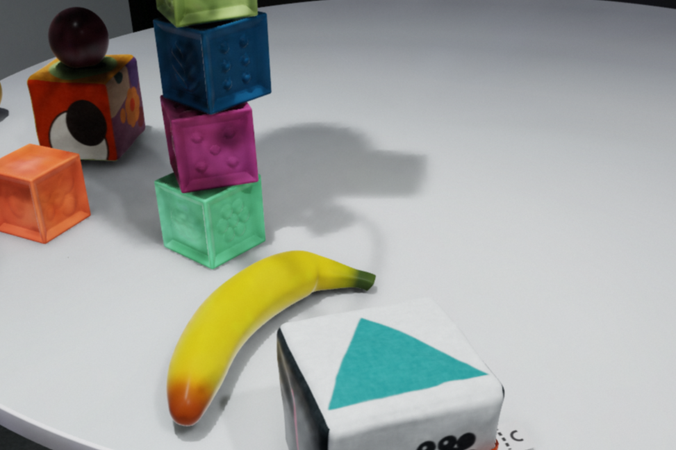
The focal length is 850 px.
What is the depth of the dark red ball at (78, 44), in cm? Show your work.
True size ≈ 5.1 cm
Endpoints: (78, 7), (78, 68)
Size in the image = 68 − 7 = 61 px
Distance from the camera = focal length × true size ÷ size in the image = 850 × 5.1 ÷ 61 = 71.1 cm
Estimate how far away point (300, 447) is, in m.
0.383
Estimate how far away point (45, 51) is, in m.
1.668
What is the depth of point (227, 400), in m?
0.472
